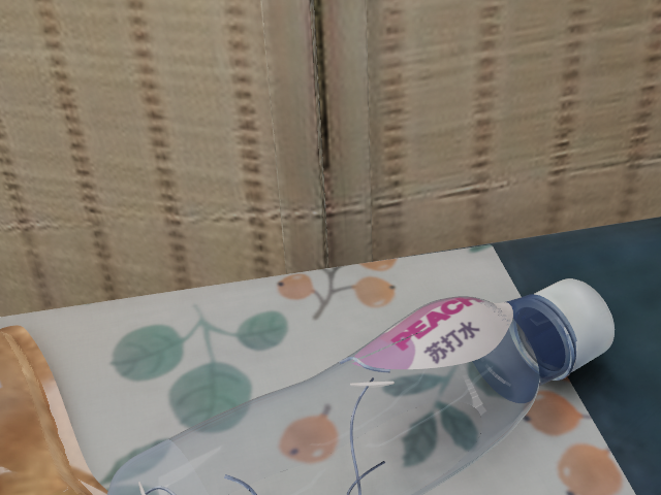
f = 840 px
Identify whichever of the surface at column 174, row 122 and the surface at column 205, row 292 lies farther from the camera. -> surface at column 174, row 122
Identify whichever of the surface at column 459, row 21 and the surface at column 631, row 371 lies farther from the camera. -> surface at column 459, row 21
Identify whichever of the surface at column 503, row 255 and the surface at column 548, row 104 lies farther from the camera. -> surface at column 548, row 104
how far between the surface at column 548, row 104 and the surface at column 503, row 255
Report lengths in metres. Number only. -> 0.200
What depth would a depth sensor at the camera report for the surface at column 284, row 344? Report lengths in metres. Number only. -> 0.343
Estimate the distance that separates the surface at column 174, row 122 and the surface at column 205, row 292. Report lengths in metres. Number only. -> 0.197
